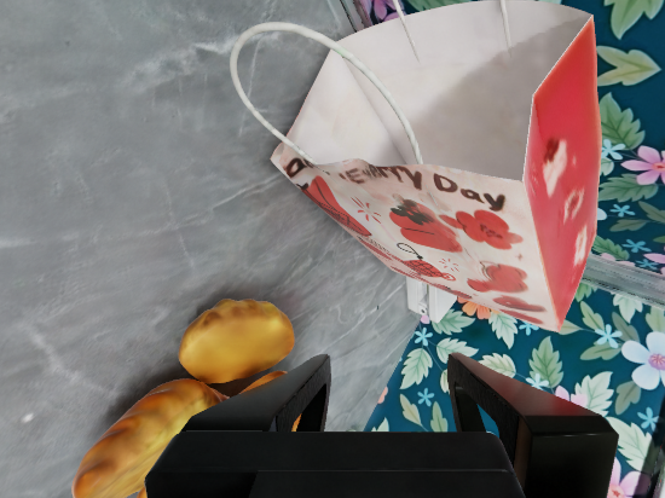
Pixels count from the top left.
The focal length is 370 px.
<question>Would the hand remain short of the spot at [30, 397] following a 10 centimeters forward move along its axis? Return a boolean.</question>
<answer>False</answer>
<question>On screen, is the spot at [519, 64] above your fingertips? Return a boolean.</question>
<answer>True.</answer>
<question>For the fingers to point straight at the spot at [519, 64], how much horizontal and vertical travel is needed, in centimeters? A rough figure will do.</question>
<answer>Right 10 centimeters, then up 15 centimeters.</answer>
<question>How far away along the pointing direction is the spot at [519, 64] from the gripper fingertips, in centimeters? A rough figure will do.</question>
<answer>~16 centimeters.</answer>
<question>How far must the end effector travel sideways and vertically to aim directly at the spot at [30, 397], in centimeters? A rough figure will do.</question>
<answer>Left 21 centimeters, then down 5 centimeters.</answer>
